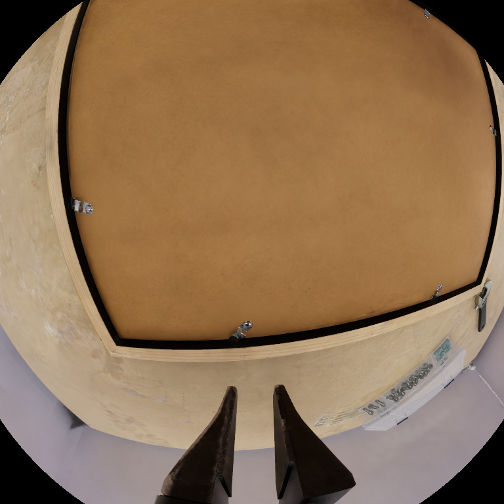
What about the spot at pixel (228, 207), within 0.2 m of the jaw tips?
yes

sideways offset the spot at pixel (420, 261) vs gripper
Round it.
14 cm to the right

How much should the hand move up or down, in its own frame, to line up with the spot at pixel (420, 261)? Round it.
8 cm up

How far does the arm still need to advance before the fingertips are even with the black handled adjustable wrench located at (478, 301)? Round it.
7 cm

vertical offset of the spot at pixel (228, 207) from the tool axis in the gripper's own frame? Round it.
12 cm up

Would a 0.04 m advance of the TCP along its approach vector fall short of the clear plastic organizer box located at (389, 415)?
yes

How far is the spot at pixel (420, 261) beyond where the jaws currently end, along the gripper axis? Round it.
3 cm

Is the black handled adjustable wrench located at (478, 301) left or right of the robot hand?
right

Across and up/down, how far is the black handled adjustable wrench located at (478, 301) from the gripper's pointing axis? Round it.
35 cm to the right, then 1 cm up

